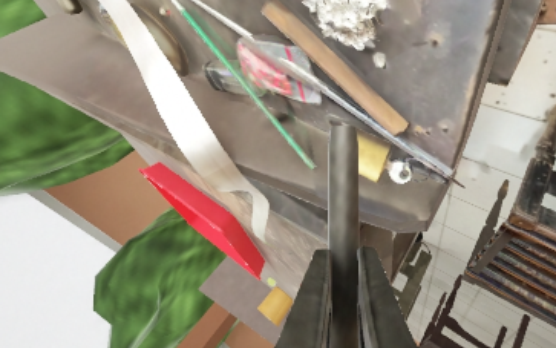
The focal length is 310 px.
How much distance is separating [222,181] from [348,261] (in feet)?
0.519

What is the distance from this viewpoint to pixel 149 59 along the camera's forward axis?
0.762ft

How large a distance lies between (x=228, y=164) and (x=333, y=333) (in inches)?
6.00

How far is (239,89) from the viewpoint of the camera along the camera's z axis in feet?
0.799

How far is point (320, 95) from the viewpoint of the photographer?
192mm

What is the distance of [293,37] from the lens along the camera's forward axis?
6.18 inches

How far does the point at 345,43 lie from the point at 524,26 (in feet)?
0.257

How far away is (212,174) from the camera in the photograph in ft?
0.770

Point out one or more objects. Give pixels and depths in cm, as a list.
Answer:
- brown wooden stick (366, 97): 15.4 cm
- red plastic tray (172, 189): 65.2 cm
- long silver strip (187, 128): 22.4 cm

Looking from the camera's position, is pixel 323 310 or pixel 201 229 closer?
pixel 323 310

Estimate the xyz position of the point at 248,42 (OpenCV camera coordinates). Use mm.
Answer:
(-16, -84, 194)

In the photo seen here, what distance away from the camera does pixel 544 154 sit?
67.9cm

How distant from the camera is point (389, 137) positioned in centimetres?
16.9

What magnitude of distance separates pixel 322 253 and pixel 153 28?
260 millimetres

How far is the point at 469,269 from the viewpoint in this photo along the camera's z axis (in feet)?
3.122

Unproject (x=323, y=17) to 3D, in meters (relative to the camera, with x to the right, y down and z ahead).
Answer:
(0.023, -0.076, 0.140)
